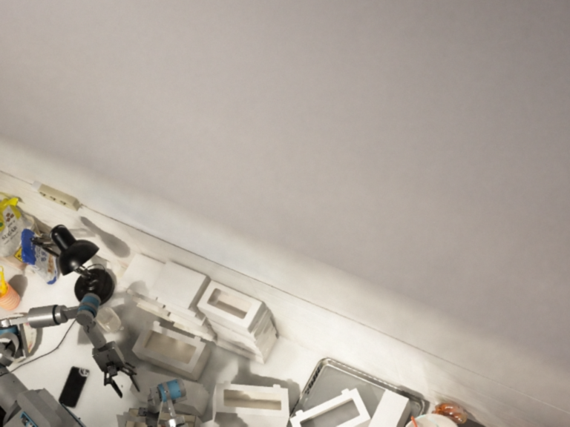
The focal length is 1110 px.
distance from camera to the surface at (x=228, y=336) (metres):
3.9
the black desk lamp located at (x=77, y=250) depth estimate (metres):
3.8
the surface at (x=147, y=303) z-depth (metres):
4.1
range to the white window box located at (x=182, y=360) (metres):
4.0
